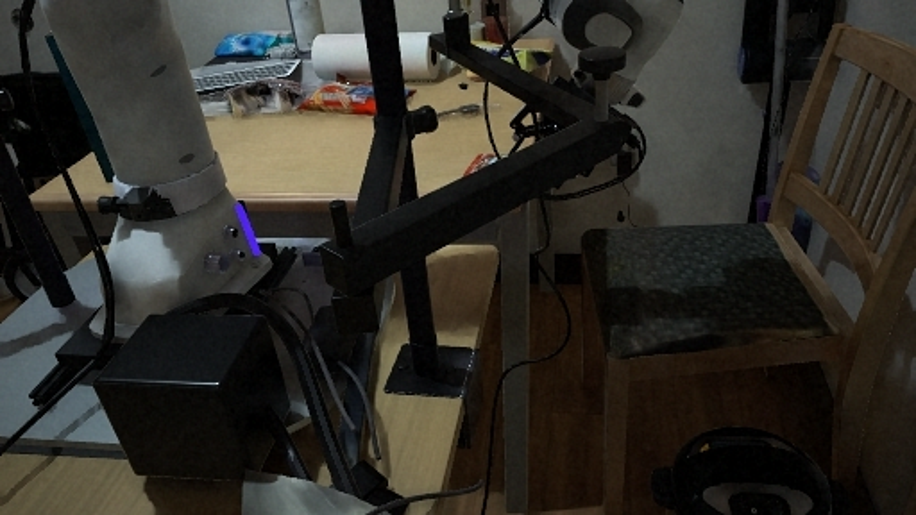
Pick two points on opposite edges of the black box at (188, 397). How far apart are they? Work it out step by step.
Actual size ≈ 16.7 cm
Edge pixels: (98, 397), (289, 397)
Apparent size = 289 − 98 = 191 px
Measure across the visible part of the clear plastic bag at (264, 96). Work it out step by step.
Actual size ≈ 15.1 cm
Edge pixels: (230, 100), (302, 92)
Apparent size = √((302 − 230)² + (100 − 92)²) = 72 px
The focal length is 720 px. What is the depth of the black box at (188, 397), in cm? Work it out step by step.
Depth = focal length × actual size / apparent size = 720 × 16.7 / 191 = 63.0 cm
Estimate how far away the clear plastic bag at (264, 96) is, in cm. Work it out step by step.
Depth = focal length × actual size / apparent size = 720 × 15.1 / 72 = 151.0 cm
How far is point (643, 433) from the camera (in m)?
1.721
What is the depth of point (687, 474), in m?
1.271
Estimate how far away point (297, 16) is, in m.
1.762
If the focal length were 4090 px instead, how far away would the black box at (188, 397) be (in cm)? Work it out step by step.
Depth = focal length × actual size / apparent size = 4090 × 16.7 / 191 = 357.6 cm
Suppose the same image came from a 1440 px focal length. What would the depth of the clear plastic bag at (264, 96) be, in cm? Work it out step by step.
Depth = focal length × actual size / apparent size = 1440 × 15.1 / 72 = 302.0 cm
